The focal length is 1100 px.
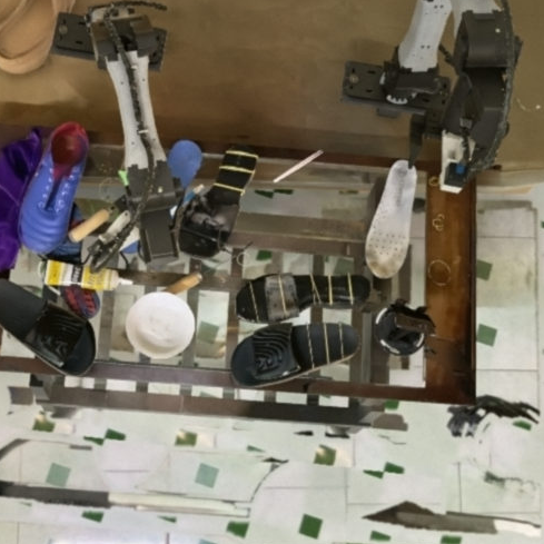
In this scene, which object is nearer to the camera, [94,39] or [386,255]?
[94,39]

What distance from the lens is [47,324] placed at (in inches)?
73.81

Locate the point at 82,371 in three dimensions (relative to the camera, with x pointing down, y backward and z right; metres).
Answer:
(0.171, -1.894, -0.327)

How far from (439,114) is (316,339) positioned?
0.469 metres

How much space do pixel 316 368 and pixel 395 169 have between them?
418 mm

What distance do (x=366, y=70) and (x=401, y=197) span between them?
260 mm

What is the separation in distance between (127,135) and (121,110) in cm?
3.8

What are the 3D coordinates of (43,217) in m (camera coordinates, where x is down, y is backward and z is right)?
(-0.097, -1.942, -0.404)

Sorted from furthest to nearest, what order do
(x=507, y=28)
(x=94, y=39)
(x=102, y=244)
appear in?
(x=102, y=244) → (x=94, y=39) → (x=507, y=28)

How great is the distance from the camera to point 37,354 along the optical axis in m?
1.896

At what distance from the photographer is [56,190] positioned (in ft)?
6.560

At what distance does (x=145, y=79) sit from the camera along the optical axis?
1.665m

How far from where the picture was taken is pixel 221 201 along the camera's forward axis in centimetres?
201.3

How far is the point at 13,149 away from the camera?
2.011 metres

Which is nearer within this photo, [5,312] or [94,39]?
[94,39]

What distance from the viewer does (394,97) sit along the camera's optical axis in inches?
82.66

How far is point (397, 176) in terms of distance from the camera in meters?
2.079
